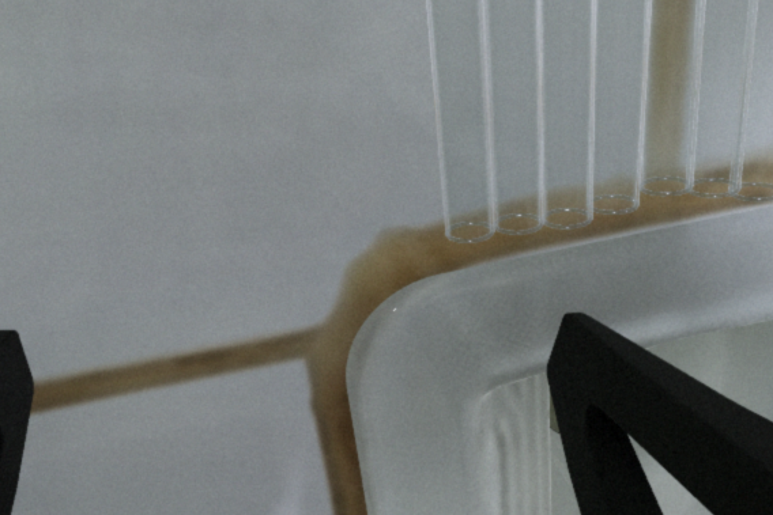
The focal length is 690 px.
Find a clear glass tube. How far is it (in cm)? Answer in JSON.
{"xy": [464, 165], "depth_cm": 15.1}
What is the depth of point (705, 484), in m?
0.078
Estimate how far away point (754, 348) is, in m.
0.467
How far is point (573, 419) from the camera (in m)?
0.109
